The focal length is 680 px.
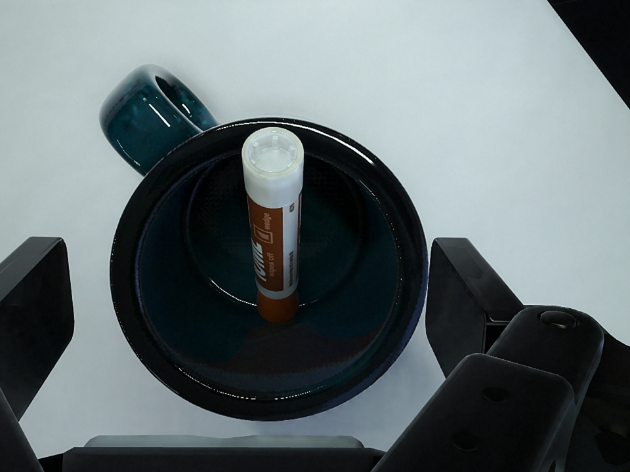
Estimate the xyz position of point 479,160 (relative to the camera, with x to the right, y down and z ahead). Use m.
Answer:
(0.073, -0.034, 0.307)

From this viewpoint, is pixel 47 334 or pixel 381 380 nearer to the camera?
pixel 47 334

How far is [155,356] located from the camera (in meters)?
0.224

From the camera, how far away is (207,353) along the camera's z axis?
24.7 cm

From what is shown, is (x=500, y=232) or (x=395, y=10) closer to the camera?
(x=395, y=10)

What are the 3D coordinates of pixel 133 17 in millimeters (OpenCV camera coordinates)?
(-77, -93, 285)

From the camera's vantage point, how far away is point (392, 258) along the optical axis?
23.2 cm

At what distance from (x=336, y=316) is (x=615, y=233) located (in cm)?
13.9

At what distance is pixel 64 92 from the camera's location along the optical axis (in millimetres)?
291

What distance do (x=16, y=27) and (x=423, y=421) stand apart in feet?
0.920

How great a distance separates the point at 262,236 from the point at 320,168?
2.90 inches

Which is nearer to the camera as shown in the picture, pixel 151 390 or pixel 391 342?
pixel 391 342

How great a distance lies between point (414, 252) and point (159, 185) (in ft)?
0.275

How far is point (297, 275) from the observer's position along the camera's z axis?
0.265 m

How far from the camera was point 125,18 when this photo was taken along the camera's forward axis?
0.935 feet

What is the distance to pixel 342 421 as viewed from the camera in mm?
336

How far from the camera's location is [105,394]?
32.7 cm
